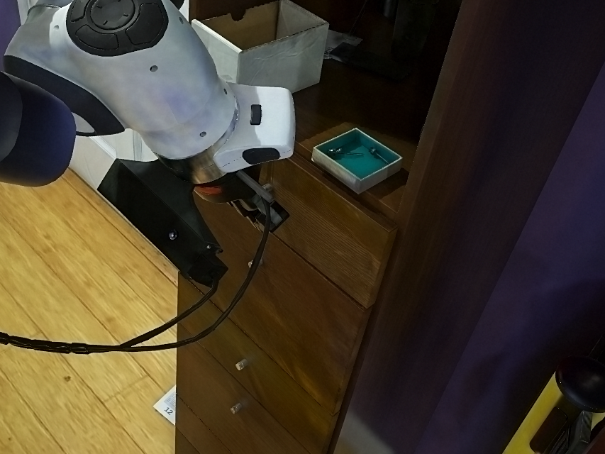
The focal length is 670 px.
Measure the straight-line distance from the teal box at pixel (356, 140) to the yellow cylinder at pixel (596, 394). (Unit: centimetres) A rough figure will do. The distance is about 37 centimeters.
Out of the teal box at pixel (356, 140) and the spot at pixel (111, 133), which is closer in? That's the spot at pixel (111, 133).
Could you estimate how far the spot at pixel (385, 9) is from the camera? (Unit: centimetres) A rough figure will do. Its depth is about 103 centimeters.
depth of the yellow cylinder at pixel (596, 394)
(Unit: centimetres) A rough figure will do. About 65 centimeters from the camera.
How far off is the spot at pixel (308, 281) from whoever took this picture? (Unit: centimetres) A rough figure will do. Maybe 83 centimeters.
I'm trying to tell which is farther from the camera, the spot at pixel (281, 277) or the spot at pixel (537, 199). I think the spot at pixel (537, 199).
